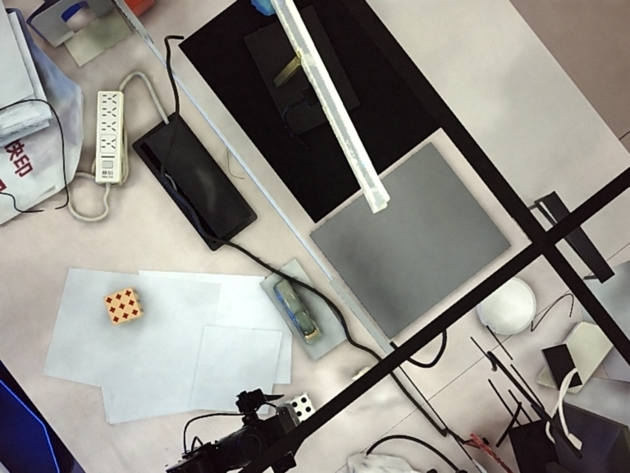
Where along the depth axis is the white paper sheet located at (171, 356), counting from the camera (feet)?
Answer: 8.4 ft
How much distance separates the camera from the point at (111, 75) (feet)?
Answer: 8.5 ft
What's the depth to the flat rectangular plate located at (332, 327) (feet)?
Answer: 8.4 ft
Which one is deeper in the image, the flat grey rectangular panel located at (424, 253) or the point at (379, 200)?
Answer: the flat grey rectangular panel located at (424, 253)
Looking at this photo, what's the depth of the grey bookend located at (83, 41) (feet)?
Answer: 8.5 ft
